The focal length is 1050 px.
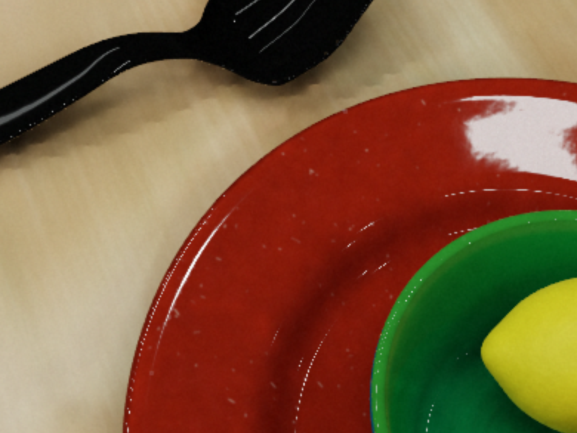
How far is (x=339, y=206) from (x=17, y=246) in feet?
0.360

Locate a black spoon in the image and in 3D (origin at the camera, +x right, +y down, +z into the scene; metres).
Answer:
(240, 37), at (-0.018, -0.068, 0.399)

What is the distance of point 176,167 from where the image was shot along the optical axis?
0.372m

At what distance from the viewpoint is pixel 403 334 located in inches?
11.29

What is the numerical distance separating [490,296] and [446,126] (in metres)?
0.072

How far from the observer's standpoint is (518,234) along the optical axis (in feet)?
0.991

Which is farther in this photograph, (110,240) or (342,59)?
(342,59)

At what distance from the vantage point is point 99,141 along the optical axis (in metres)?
0.375

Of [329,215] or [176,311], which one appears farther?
[329,215]

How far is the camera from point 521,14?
0.419 metres

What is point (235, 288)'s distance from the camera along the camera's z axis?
32.7cm

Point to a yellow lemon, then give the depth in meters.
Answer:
(576, 361), 0.280 meters

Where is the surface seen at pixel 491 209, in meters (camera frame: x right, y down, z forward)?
(0.069, -0.002, 0.362)

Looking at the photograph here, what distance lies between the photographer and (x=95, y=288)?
346mm

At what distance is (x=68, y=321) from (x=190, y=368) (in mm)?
52

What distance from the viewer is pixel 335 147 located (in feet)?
1.155

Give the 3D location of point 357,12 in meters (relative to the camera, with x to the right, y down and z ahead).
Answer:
(0.024, -0.072, 0.378)

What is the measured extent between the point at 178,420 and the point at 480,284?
0.316ft

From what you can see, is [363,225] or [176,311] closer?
[176,311]
